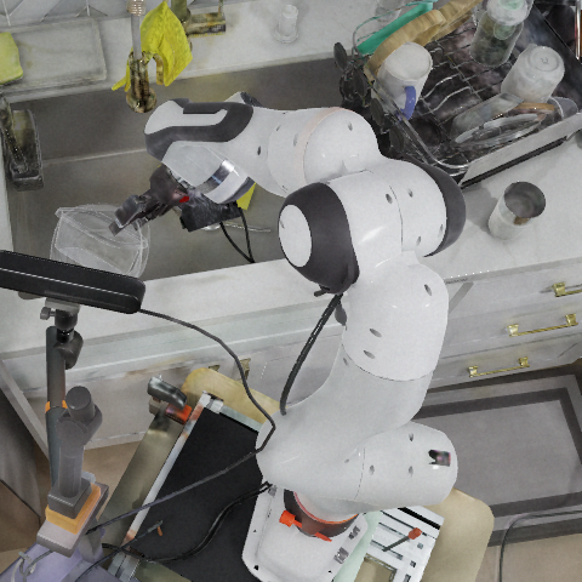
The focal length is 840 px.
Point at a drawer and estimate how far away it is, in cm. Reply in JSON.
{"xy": [446, 366], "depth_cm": 199.9}
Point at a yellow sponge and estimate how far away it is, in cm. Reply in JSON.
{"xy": [1, 49], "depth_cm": 153.5}
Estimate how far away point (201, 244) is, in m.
1.69
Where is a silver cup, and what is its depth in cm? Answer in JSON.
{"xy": [523, 197], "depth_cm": 140.3}
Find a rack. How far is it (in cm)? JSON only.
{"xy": [560, 33], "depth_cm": 146.9}
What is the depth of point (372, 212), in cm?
88.4
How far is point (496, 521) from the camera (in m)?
2.15
